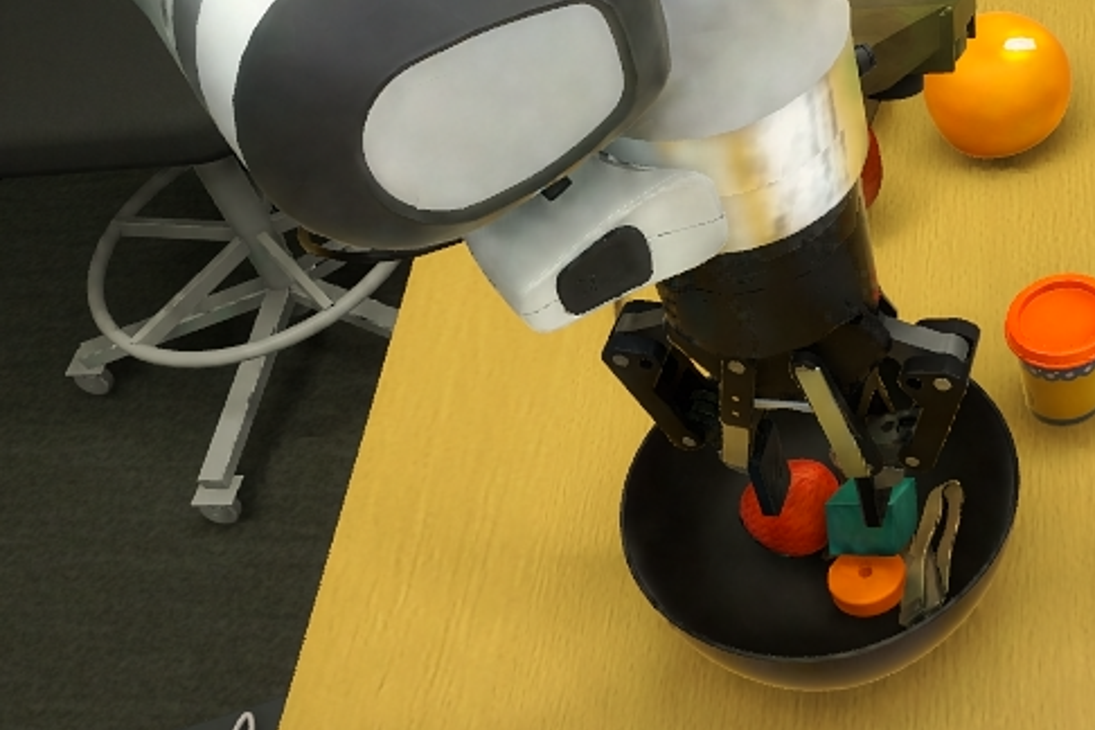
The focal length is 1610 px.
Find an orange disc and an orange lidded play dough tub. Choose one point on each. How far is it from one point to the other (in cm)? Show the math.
Orange disc: pixel (875, 580), depth: about 70.3 cm
Orange lidded play dough tub: pixel (1075, 404), depth: about 73.6 cm
Offset in the image plane: about 12.4 cm
Depth offset = 73.6 - 70.3 = 3.3 cm
Straight-line distance = sqrt(offset in the image plane^2 + depth offset^2) = sqrt(12.4^2 + 3.3^2) = 12.8 cm
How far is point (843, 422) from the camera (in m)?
0.579
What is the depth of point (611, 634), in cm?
73.8
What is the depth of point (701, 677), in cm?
71.3
